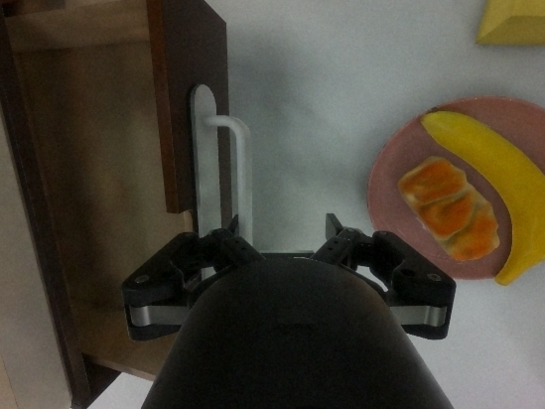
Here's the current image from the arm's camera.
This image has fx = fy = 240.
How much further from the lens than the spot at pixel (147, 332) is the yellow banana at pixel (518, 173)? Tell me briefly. Around 4.3 inches, I think.
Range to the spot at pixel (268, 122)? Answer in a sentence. That's 12.4 inches.
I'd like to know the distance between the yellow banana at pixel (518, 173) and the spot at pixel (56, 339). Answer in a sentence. That's roughly 17.0 inches.
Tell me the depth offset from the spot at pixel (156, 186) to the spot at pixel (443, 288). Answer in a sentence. My estimate is -6.2 inches.
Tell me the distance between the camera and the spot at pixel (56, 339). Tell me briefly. 8.2 inches.
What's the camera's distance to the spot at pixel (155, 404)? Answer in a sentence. The camera is 1.8 inches from the spot at pixel (155, 404).
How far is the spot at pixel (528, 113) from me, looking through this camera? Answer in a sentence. It's roughly 8.4 inches from the lens.
